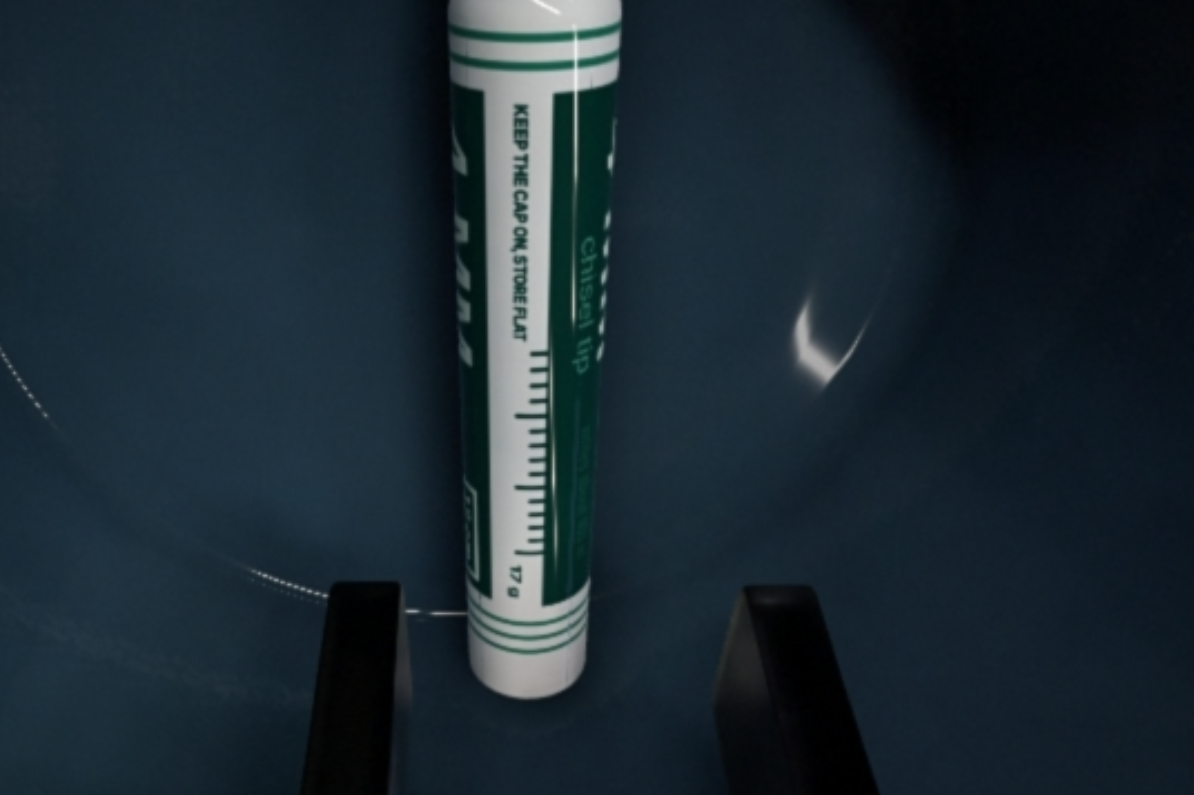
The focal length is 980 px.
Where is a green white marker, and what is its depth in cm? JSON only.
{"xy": [526, 519], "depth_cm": 12.2}
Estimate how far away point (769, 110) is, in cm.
11.6
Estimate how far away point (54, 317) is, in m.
0.124
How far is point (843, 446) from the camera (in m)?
0.141
